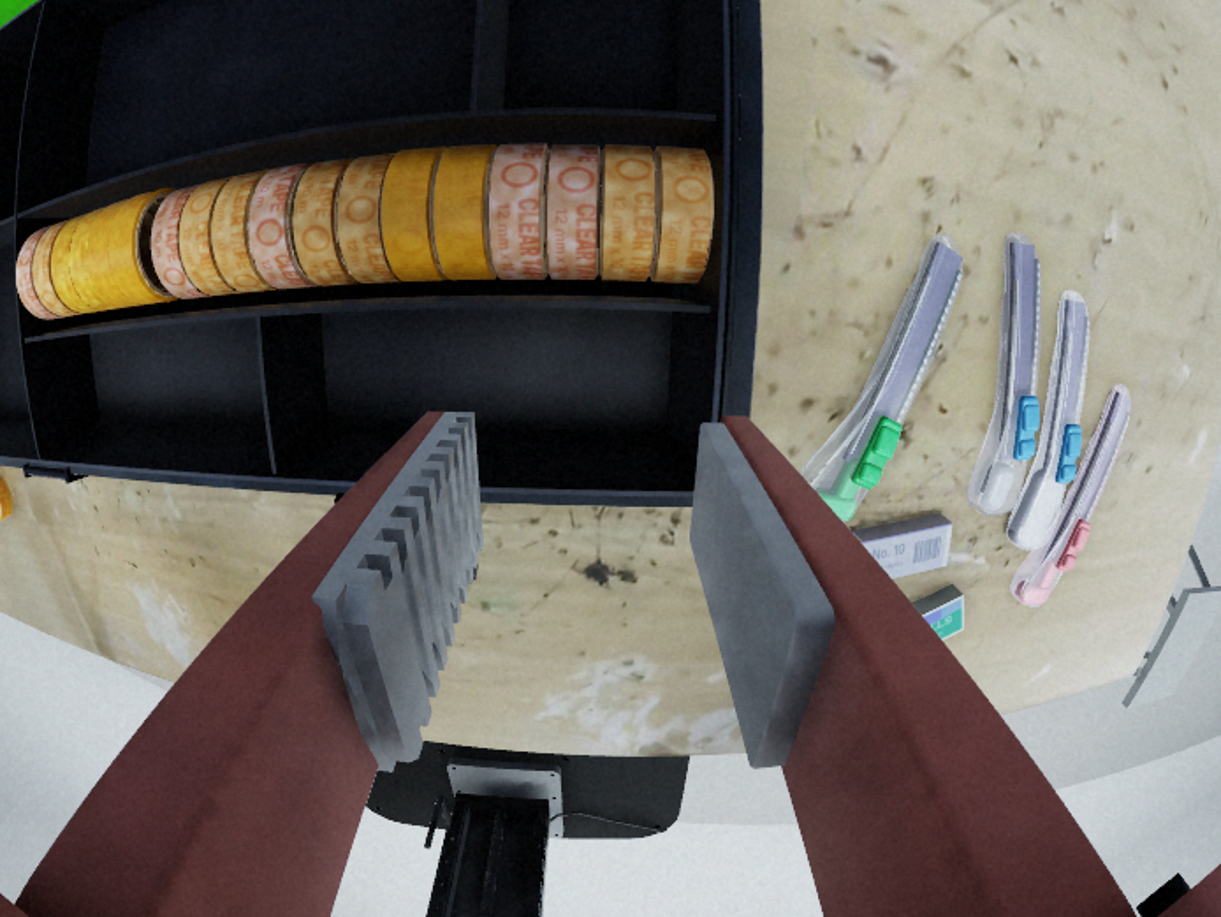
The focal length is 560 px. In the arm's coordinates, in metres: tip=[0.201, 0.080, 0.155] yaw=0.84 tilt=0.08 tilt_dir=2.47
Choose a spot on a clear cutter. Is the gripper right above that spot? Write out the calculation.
Clear cutter: at (1003, 442)
Where the gripper would land: (592, 369)
Error right in the picture ≈ 0.200 m
Error up in the picture ≈ -0.034 m
Picture right, in the arm's axes = (cos(yaw), sin(yaw)) = (cos(0.84), sin(0.84)) = (0.667, 0.745)
Picture up, in the arm's axes = (-sin(yaw), cos(yaw)) = (-0.745, 0.667)
Move = error right × picture right + error up × picture up = 0.200 × (0.667, 0.745) + (-0.034) × (-0.745, 0.667) = (0.159, 0.126) m
Goal = tip + move = (0.201, 0.080) + (0.159, 0.126) = (0.360, 0.206) m
Distance to move = √(0.159² + 0.126²) = 0.203 m
Lined up (within 0.02 m)? 0.203 ≥ 0.02, so no
